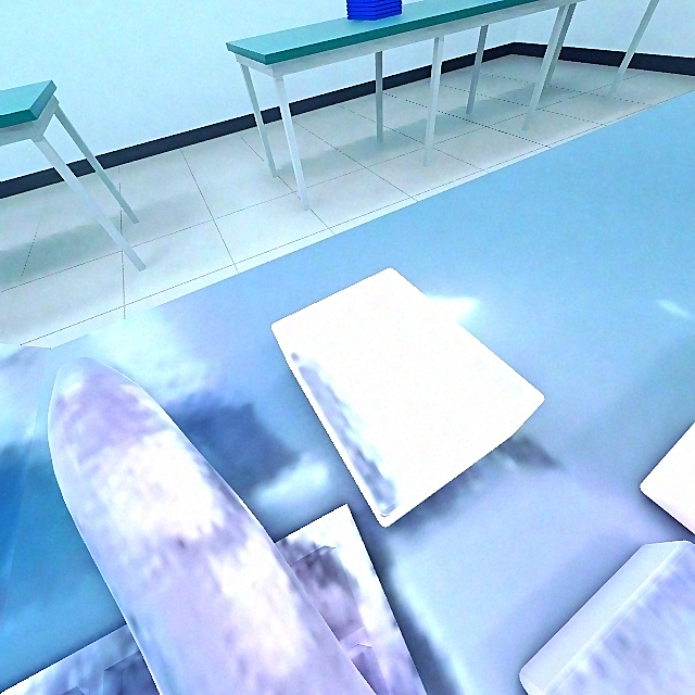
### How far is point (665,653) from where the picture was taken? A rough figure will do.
The depth is 12 cm.

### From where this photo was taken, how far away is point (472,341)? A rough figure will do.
The depth is 20 cm.

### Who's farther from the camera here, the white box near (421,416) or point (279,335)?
The farther one is point (279,335).

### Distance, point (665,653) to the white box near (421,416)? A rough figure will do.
I'd say 13 cm.

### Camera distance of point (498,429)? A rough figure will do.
Its depth is about 16 cm.

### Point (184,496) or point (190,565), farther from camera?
Point (184,496) is more distant.

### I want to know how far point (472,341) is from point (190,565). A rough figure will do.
I get 21 cm.

